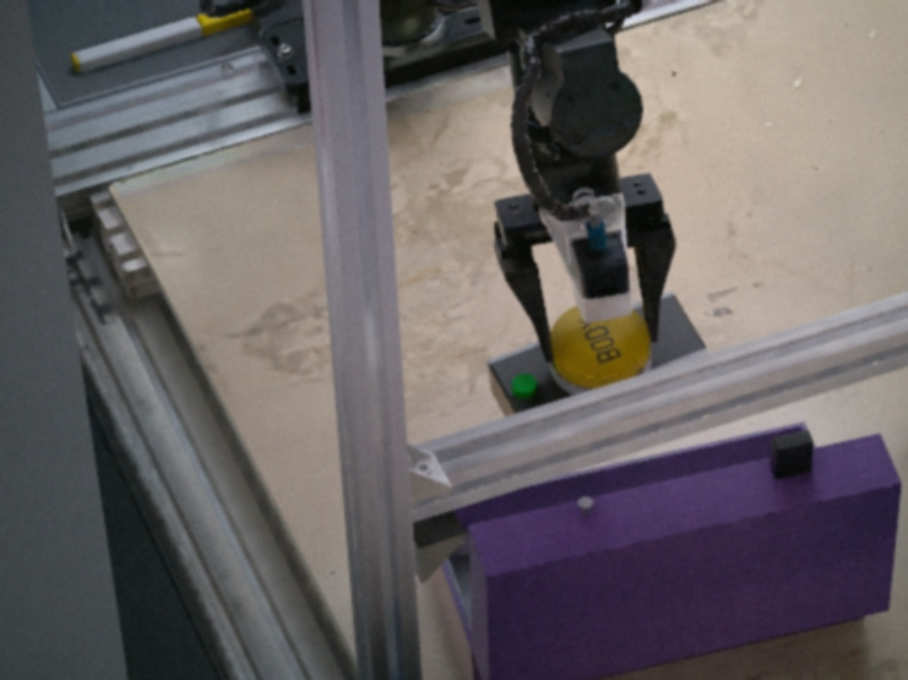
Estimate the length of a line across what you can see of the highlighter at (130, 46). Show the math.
Physical size ≈ 10.1 cm
Edge pixels: (72, 64), (199, 26)
Size in pixels = sqrt((199 - 72)^2 + (64 - 26)^2) = 133 px
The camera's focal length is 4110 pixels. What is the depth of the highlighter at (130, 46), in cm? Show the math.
Depth = focal length * physical size / size in pixels = 4110 * 10.1 / 133 = 312.1 cm
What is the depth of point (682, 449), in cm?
272.5
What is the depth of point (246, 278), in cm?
293.4
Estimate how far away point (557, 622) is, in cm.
253.2
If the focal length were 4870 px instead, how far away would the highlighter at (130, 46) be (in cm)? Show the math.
Depth = focal length * physical size / size in pixels = 4870 * 10.1 / 133 = 369.8 cm
